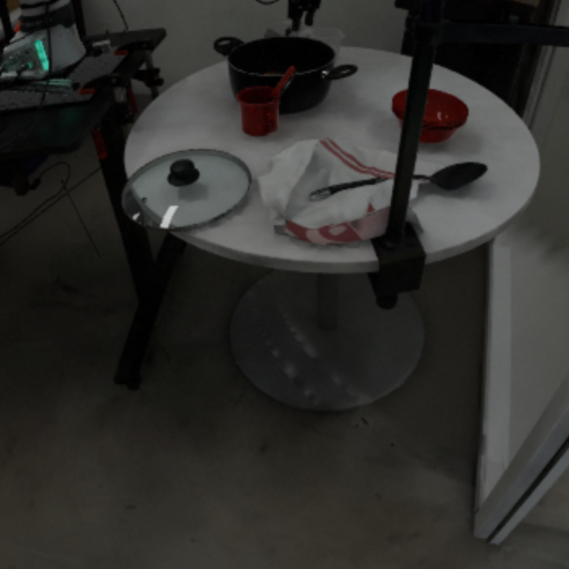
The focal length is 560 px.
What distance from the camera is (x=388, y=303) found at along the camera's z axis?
98.4 centimetres

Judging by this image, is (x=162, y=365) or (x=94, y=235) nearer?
(x=162, y=365)

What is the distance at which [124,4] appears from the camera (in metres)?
2.373

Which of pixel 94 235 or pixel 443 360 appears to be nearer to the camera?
pixel 443 360

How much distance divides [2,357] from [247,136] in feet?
3.833

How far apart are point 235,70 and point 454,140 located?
497mm

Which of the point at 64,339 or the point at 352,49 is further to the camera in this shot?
the point at 64,339

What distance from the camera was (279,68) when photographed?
135.3 centimetres

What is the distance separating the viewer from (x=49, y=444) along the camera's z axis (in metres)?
1.486

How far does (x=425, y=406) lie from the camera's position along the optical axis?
1.508 metres

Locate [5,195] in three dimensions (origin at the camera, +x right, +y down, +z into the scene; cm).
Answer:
(-130.2, -44.7, 237.0)

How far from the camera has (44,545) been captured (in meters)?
1.276

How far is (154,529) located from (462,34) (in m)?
1.274

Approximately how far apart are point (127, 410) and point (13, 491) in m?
0.417

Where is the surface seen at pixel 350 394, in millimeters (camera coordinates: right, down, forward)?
(185, 309, 1528)

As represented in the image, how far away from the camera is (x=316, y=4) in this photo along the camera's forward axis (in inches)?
53.70

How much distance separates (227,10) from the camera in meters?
2.296
